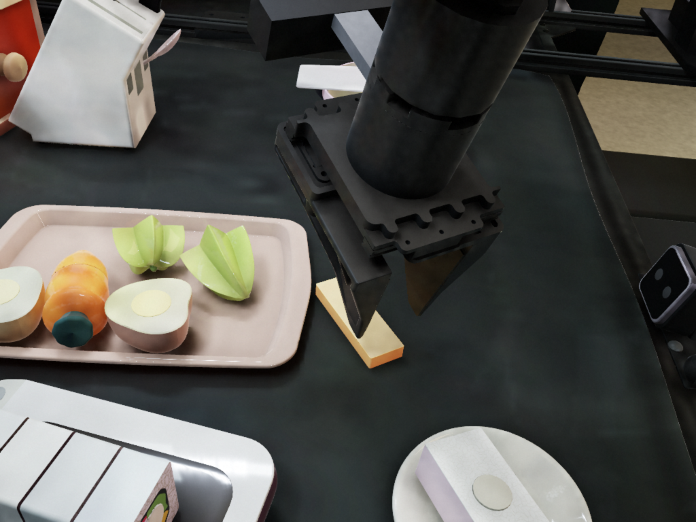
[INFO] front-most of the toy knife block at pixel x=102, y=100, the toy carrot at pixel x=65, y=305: toy carrot
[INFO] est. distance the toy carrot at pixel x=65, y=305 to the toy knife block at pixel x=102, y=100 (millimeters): 236
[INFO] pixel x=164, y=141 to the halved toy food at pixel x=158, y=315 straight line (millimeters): 265
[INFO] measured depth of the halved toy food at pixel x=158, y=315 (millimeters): 381
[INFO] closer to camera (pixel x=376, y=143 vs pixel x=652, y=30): pixel x=376, y=143
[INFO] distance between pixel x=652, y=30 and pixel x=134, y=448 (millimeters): 888
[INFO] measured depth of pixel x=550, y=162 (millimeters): 615
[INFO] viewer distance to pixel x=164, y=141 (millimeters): 598
